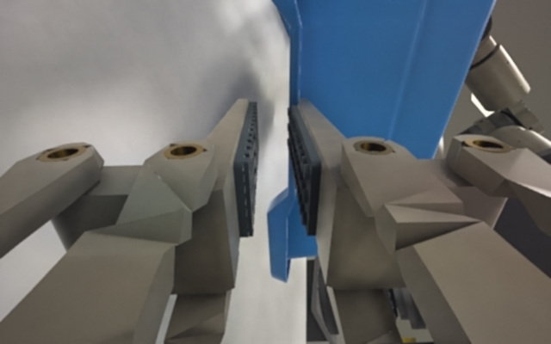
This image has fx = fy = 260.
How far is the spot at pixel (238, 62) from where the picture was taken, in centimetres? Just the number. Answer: 32.4
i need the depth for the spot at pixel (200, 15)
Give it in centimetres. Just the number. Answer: 26.3
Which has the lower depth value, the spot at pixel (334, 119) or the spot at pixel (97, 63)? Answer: spot at pixel (334, 119)
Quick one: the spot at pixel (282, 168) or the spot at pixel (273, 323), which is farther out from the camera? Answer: spot at pixel (282, 168)
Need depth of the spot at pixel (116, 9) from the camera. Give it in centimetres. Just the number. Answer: 16.3
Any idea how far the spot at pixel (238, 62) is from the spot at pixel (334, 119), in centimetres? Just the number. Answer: 25.4
